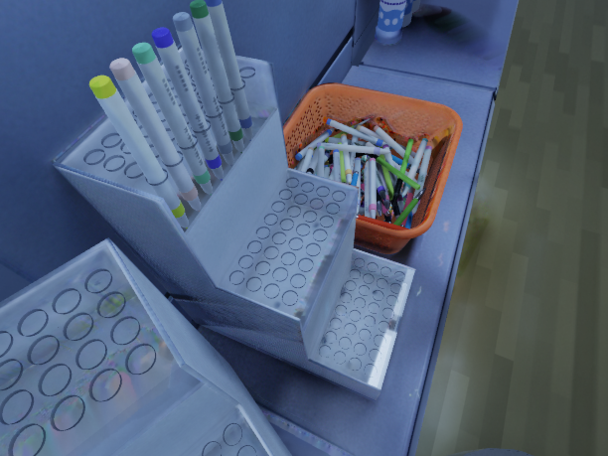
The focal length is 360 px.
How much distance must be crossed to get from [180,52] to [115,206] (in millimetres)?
148

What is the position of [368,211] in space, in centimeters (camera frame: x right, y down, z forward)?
(9.5, -2.5, 52.6)

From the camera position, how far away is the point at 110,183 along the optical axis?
0.219m

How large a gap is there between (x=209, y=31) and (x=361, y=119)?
0.432 m

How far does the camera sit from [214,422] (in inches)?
9.71

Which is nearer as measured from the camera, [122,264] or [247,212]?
[122,264]

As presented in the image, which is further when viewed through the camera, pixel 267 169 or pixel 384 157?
pixel 384 157

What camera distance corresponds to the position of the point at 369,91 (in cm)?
58.0

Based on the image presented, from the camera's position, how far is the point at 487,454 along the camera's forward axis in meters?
0.941

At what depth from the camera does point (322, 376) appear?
0.417 m

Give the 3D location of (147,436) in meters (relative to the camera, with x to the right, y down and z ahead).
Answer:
(-0.081, 0.108, 0.184)

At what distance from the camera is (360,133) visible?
0.609 metres

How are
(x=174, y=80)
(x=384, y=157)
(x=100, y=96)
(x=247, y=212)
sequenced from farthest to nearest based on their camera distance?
1. (x=384, y=157)
2. (x=247, y=212)
3. (x=174, y=80)
4. (x=100, y=96)

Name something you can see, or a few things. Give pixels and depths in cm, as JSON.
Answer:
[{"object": "indigo-capped white marker", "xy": [188, 104], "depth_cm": 22.6}, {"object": "pink-capped white marker", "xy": [158, 131], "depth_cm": 20.7}, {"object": "green-capped white marker", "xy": [204, 21], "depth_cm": 21.4}, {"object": "yellow-capped white marker", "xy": [127, 122], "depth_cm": 18.4}]

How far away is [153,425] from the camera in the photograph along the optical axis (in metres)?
0.181

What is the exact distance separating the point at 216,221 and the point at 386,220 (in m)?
0.319

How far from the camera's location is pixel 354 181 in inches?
21.65

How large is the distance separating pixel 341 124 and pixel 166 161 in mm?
440
